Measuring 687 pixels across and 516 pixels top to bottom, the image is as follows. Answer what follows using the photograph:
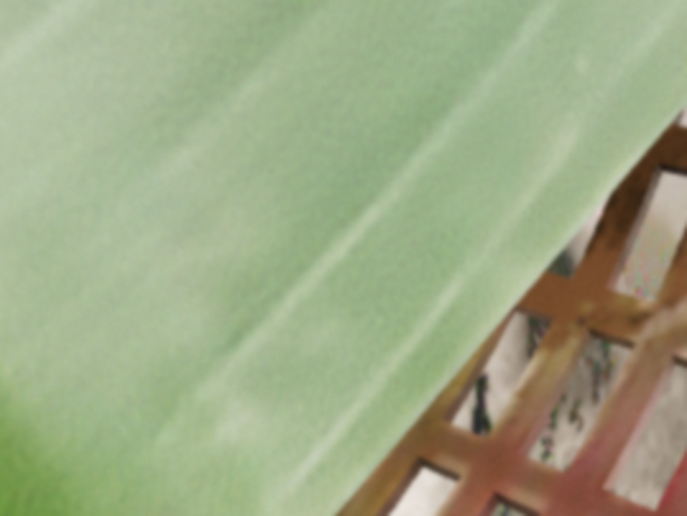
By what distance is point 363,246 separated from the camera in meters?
0.133

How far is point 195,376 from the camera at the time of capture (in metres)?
0.120

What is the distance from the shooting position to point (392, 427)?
5.45 inches

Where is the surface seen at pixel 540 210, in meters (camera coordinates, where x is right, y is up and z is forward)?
(0.022, 0.005, 0.151)

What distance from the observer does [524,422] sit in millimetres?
202

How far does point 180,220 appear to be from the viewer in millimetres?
117

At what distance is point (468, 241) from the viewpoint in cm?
14.4

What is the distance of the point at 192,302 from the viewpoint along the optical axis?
11.9cm

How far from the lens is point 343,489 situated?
0.441 feet

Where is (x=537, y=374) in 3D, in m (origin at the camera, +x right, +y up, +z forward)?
(0.030, -0.018, 0.207)

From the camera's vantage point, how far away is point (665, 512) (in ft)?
0.607
